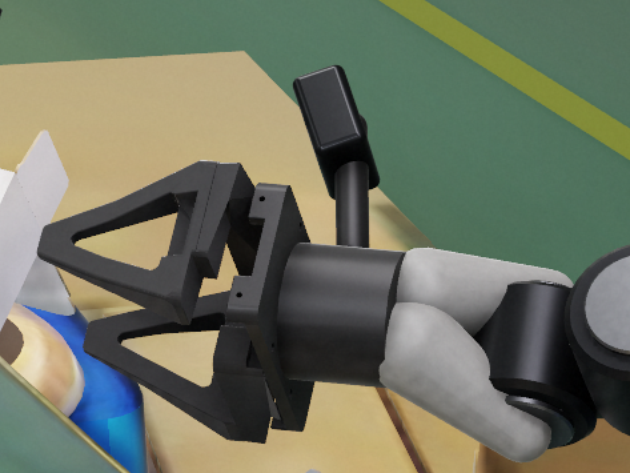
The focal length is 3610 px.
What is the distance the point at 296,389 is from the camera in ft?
4.929

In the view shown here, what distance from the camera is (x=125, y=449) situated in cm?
275.6

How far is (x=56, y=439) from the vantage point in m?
2.026

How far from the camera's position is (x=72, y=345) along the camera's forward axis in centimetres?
282.4

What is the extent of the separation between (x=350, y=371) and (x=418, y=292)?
0.042m

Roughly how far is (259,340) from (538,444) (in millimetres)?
122

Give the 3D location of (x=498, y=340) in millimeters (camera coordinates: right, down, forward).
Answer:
(75, 42, 1469)

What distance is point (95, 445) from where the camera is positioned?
2.023 metres

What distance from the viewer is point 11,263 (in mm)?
1539

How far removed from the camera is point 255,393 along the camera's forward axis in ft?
4.901

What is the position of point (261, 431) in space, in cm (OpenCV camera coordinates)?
(-2.3, 8.2, 152.5)

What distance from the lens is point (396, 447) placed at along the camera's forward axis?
3079 mm

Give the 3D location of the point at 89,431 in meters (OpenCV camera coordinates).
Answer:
(-0.171, 0.148, 2.735)

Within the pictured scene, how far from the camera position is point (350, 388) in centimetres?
317.7
